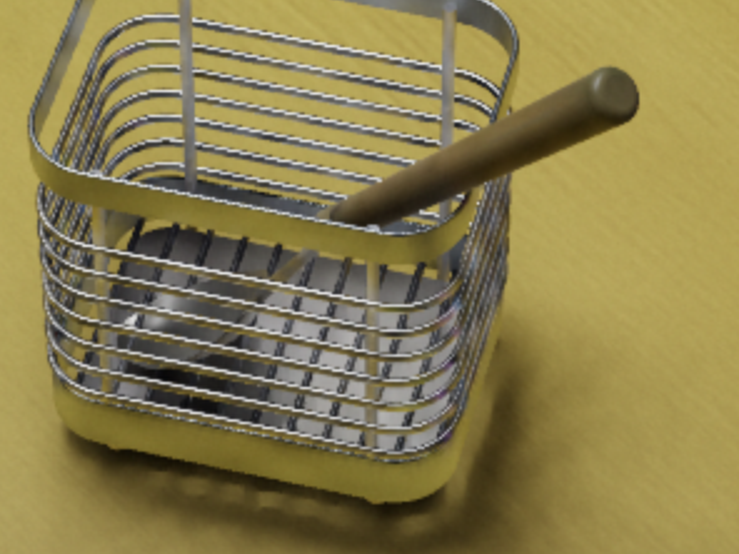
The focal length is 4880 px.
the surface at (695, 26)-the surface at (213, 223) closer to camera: The surface at (213, 223)
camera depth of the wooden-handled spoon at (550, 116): 101.7 cm
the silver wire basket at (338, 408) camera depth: 113.8 cm
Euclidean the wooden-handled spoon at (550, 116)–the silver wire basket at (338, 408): 14.4 cm
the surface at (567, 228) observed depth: 118.9 cm
